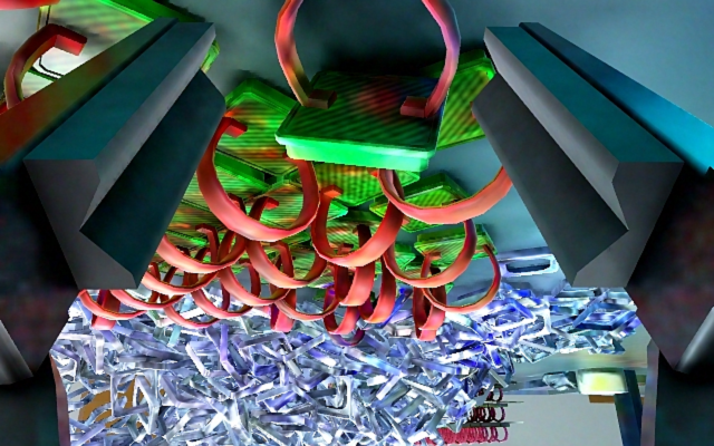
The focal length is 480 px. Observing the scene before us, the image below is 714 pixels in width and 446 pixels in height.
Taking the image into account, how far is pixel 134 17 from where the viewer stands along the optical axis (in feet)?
0.419

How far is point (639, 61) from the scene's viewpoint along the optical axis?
15.8cm

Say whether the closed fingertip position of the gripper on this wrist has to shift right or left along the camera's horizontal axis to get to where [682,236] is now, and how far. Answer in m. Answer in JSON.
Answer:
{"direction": "right", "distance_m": 0.039}

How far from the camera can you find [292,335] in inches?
16.53

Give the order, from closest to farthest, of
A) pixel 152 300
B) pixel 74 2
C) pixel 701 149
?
pixel 701 149, pixel 74 2, pixel 152 300

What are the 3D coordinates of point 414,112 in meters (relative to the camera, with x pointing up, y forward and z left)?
(0.031, 0.135, -0.016)

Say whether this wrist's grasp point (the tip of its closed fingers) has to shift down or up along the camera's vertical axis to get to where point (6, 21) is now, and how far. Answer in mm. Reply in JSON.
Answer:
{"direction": "up", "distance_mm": 21}

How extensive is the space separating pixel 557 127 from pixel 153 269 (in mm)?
299

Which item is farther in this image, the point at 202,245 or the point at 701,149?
the point at 202,245

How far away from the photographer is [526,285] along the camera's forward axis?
0.416 m

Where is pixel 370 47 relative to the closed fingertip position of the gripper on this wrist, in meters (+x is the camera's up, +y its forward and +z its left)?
(0.017, 0.038, -0.006)

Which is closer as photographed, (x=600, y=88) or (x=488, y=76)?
(x=600, y=88)

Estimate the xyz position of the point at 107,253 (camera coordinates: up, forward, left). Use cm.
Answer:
(-0.4, 5.9, 3.1)

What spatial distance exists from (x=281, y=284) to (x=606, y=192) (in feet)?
0.598

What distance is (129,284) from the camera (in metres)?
0.062

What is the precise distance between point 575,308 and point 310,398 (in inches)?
10.26

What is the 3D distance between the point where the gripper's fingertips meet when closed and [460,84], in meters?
0.056

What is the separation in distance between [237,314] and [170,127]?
0.736ft

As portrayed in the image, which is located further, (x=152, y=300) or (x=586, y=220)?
(x=152, y=300)

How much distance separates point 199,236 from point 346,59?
0.527ft

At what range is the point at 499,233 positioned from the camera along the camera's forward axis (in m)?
0.300

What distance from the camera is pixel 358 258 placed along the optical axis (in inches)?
7.66

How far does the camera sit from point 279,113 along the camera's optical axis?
16.9 centimetres

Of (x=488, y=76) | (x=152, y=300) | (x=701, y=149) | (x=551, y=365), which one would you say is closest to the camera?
(x=701, y=149)

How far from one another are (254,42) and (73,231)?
0.352 ft

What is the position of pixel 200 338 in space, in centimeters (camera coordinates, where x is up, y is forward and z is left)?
(-13.1, 54.6, 17.8)

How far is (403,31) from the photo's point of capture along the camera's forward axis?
5.70 inches
